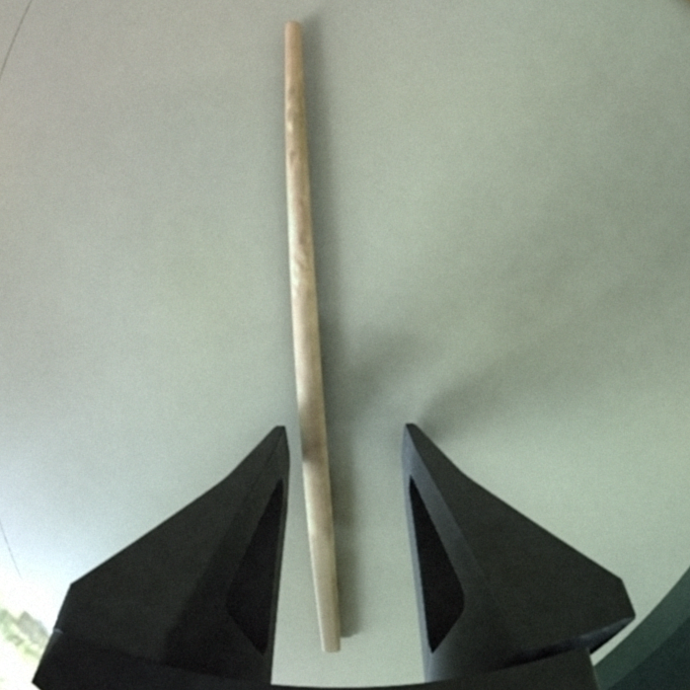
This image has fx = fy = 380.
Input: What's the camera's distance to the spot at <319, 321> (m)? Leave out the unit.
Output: 0.107
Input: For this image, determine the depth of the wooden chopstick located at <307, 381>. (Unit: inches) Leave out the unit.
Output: 4.1
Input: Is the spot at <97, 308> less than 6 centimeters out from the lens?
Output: No.
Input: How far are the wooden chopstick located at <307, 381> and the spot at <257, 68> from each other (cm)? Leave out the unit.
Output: 9.4
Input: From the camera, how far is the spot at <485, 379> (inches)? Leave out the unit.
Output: 4.2
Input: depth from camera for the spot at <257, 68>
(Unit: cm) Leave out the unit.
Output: 9.0
